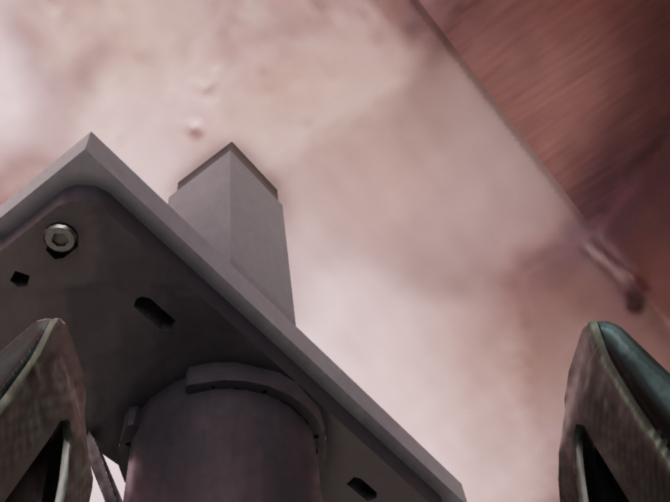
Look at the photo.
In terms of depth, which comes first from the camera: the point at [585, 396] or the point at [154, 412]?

The point at [585, 396].

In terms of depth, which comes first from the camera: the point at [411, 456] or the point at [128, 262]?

The point at [128, 262].

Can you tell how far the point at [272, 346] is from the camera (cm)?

26.9 cm.

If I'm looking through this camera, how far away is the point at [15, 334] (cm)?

24.5 cm.

